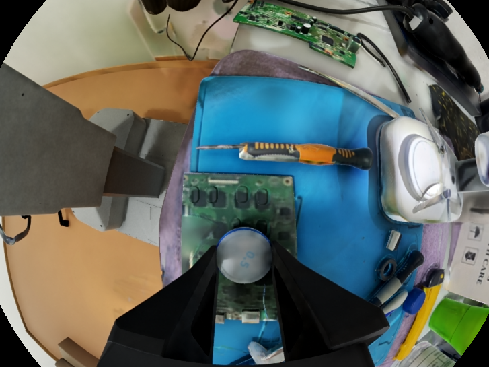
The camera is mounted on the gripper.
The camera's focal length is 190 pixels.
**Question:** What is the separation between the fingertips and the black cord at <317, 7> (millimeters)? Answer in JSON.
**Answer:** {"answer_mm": 283}

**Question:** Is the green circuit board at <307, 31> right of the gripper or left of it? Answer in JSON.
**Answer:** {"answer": "right"}

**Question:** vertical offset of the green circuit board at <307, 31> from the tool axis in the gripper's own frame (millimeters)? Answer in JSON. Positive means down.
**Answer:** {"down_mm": -170}

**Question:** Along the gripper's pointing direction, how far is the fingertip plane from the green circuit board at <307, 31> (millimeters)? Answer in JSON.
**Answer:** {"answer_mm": 113}

